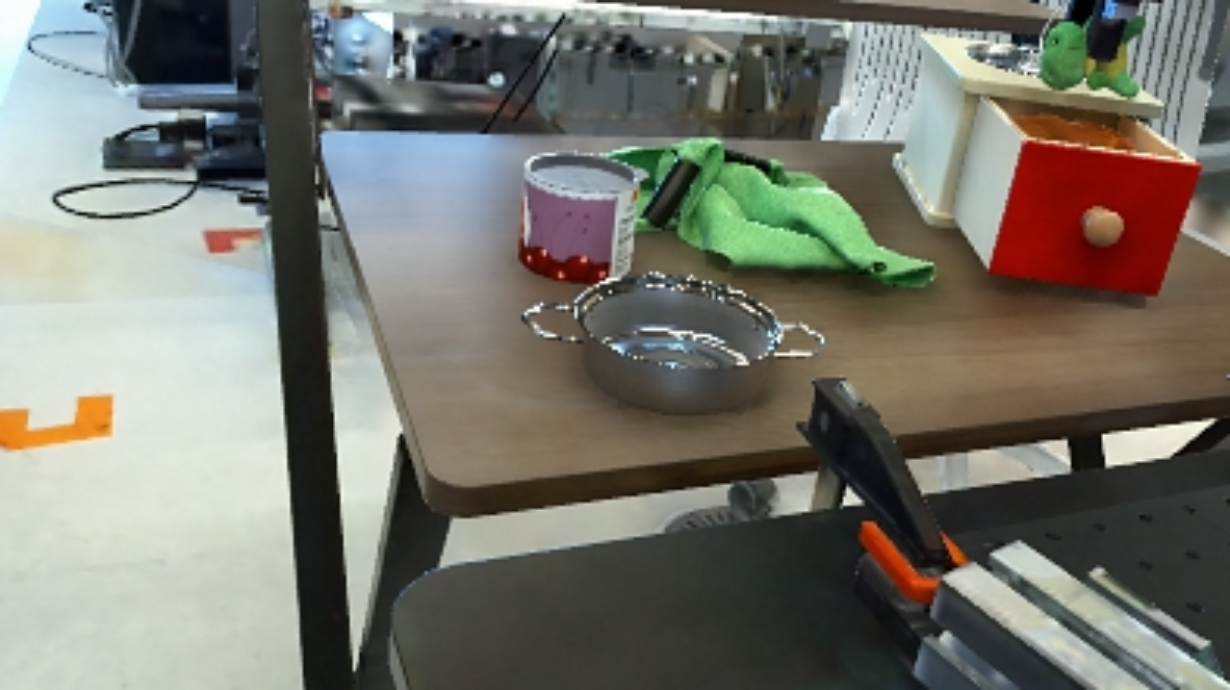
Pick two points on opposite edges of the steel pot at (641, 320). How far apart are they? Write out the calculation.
Actual size ≈ 11.7 cm
Opposite edges: (584, 345), (827, 345)
Apparent size = 827 − 584 = 243 px
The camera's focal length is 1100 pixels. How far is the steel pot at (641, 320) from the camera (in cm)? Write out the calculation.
Depth = focal length × actual size ÷ apparent size = 1100 × 11.7 ÷ 243 = 53.0 cm
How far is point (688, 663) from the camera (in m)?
0.353
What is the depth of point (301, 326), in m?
0.736
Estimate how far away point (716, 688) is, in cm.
34.5
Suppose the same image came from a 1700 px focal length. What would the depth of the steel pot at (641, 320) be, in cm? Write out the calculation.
Depth = focal length × actual size ÷ apparent size = 1700 × 11.7 ÷ 243 = 81.9 cm
